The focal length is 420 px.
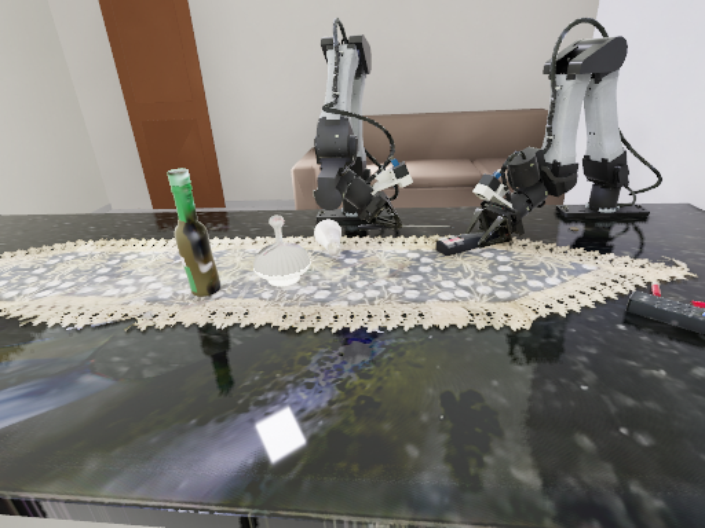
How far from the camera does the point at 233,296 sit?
0.74 m

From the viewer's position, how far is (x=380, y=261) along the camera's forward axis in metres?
0.84

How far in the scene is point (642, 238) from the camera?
89.3 cm

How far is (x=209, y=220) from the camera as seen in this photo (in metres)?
1.14

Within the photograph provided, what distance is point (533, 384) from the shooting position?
50.8 cm

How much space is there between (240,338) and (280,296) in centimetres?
12.7

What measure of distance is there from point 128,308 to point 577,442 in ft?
2.26

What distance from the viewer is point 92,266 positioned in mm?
887

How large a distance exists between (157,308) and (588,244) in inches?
33.80

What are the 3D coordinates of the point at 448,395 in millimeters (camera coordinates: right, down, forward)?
(115, 158, 498)

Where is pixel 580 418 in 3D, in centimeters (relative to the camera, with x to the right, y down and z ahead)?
(25.1, 17.0, 45.7)

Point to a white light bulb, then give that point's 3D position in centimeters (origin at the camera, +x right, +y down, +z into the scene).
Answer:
(331, 233), at (-4.5, -6.6, 88.4)

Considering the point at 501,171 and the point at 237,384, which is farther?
the point at 501,171

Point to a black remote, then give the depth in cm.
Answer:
[676,315], 59.4 cm

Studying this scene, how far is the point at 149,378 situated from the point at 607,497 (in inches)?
20.97

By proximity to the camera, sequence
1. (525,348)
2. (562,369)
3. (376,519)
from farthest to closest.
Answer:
(525,348) → (562,369) → (376,519)

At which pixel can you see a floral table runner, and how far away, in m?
[156,279], 0.811 m

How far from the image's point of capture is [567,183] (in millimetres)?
893

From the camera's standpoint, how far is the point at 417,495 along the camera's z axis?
1.259 feet

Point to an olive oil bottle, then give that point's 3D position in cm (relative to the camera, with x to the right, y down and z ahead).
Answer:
[190,241], at (-26.8, -3.8, 68.7)

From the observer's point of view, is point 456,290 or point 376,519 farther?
point 456,290
